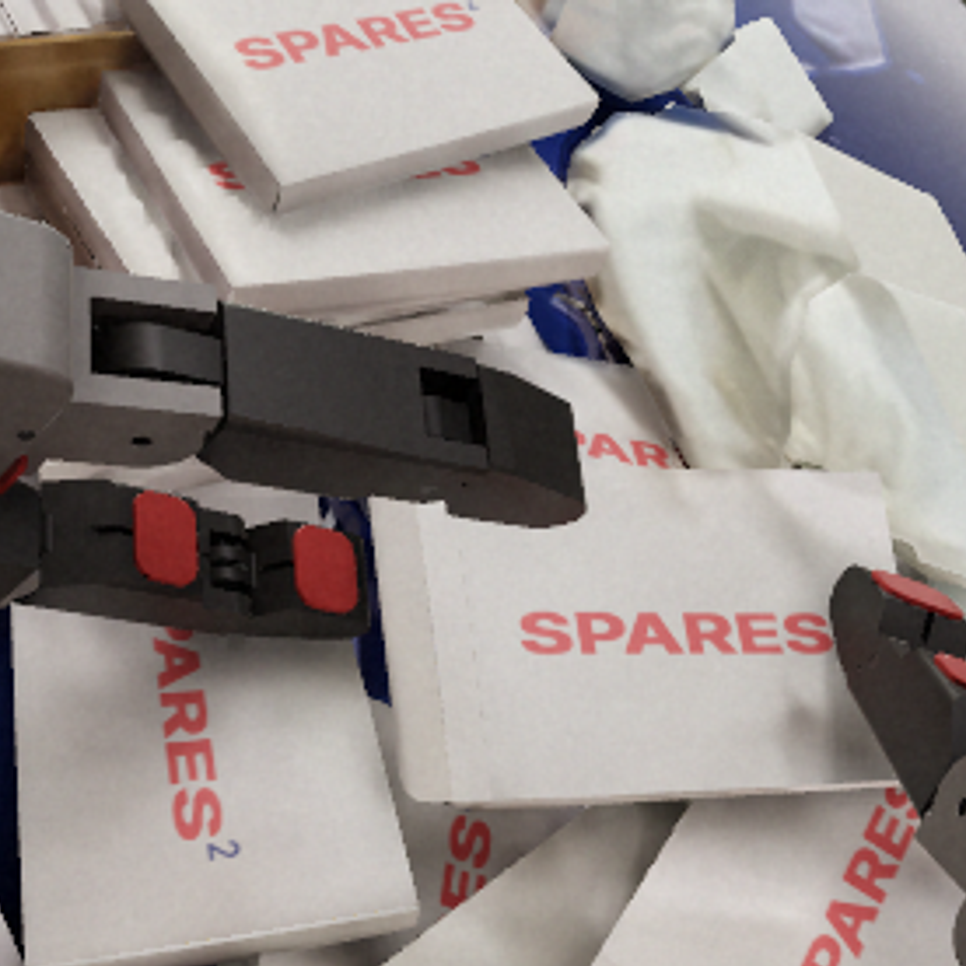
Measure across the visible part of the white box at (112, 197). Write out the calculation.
Real size ≈ 3.4 cm
Edge pixels: (73, 222), (139, 181)
Size in pixels = sqrt((139 - 73)^2 + (222 - 181)^2) = 78 px
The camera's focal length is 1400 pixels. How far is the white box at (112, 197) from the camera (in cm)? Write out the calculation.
Distance = focal length * real size / size in pixels = 1400 * 3.4 / 78 = 61.0 cm
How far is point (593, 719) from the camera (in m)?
0.532
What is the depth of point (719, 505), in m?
0.583
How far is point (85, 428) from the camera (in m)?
0.378
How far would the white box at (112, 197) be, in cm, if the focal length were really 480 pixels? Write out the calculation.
Distance = focal length * real size / size in pixels = 480 * 3.4 / 78 = 20.9 cm
